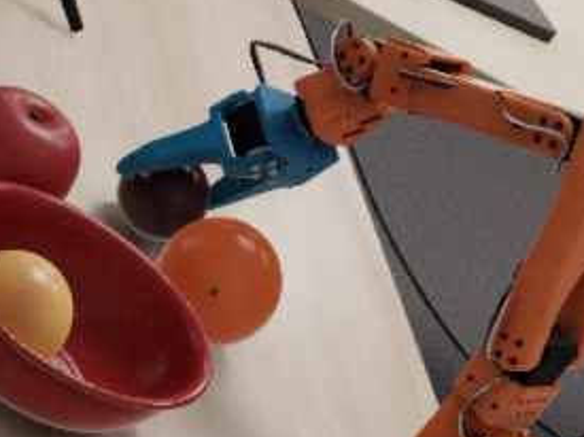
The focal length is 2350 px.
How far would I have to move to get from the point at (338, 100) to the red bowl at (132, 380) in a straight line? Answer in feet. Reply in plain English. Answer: Taking depth into account, the point at (338, 100) and the red bowl at (132, 380) are 0.7 feet apart.
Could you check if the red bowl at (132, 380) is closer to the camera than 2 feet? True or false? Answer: False.
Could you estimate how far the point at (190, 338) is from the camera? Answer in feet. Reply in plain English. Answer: In this image, the depth of the point at (190, 338) is roughly 4.0 feet.
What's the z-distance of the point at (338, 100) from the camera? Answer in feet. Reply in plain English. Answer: The camera sees the point at (338, 100) at a depth of 4.4 feet.
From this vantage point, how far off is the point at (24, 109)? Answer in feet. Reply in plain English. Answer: The z-distance from the camera to the point at (24, 109) is 4.2 feet.
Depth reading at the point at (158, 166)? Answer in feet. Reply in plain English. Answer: The camera is separated from the point at (158, 166) by 4.5 feet.
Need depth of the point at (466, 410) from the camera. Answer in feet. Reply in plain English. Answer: The depth of the point at (466, 410) is 4.1 feet.
